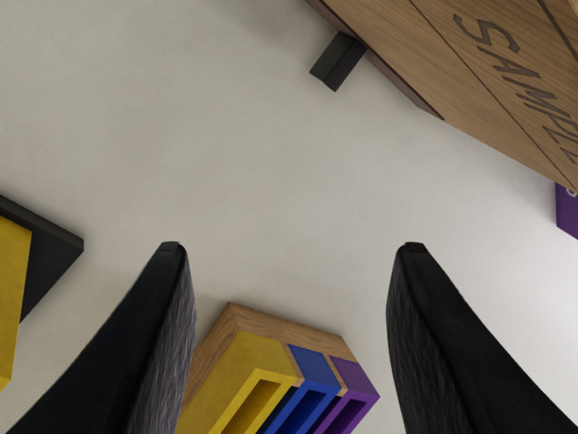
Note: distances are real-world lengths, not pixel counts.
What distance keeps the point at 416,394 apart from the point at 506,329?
0.435 m

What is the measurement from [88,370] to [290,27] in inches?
8.88

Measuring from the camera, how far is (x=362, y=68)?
0.927 ft

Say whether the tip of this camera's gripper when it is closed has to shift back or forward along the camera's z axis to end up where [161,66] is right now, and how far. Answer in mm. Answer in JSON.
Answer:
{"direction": "forward", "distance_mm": 141}

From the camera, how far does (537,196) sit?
39.1cm

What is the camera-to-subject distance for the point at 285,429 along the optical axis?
331 millimetres

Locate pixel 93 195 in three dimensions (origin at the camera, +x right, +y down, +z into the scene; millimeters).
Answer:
(-105, -12, 263)

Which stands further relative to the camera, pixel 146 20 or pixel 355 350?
pixel 355 350

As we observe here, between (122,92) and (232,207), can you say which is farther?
(232,207)

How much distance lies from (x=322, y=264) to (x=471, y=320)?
0.886 feet

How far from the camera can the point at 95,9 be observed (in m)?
0.222

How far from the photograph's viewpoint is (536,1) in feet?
0.295

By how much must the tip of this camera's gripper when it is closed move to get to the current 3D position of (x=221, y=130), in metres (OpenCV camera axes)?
(-0.038, -0.059, 0.168)

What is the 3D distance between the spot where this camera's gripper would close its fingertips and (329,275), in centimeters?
25.4

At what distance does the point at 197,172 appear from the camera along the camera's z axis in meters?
0.278

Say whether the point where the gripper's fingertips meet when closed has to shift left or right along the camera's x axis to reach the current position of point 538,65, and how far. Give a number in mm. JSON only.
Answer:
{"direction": "right", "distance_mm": 58}

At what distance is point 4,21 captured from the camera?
21.2 centimetres

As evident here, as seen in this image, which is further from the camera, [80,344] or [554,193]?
[554,193]

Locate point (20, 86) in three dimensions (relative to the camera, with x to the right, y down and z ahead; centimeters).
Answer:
(-12.3, -6.0, 22.6)

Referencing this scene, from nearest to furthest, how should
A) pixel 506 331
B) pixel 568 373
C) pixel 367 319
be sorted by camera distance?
pixel 367 319 → pixel 506 331 → pixel 568 373

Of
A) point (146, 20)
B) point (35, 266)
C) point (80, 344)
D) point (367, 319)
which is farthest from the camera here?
point (367, 319)

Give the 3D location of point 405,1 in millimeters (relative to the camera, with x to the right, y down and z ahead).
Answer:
(33, -62, 141)

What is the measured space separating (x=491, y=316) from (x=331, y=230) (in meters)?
0.212

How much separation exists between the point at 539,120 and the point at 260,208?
18.0 cm

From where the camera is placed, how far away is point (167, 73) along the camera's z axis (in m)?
0.246

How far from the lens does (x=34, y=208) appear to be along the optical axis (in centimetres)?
25.5
